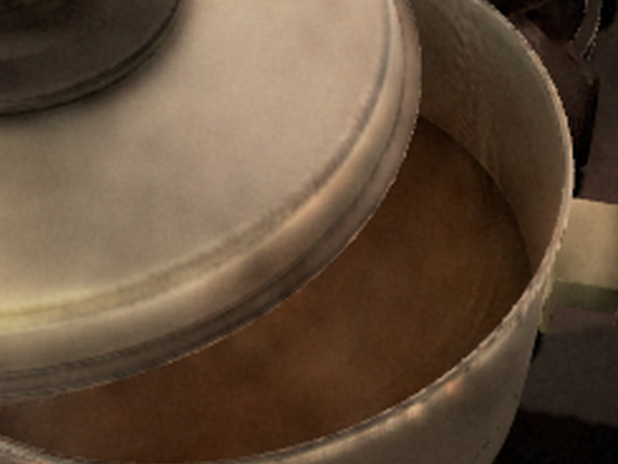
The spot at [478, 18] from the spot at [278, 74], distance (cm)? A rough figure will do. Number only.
8
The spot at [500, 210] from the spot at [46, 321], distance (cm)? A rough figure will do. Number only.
15
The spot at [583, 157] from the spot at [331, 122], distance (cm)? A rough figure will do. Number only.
23
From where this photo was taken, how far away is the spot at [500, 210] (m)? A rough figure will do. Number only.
0.28
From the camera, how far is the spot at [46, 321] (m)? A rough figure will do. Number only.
0.18
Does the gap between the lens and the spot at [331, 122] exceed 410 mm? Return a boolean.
False
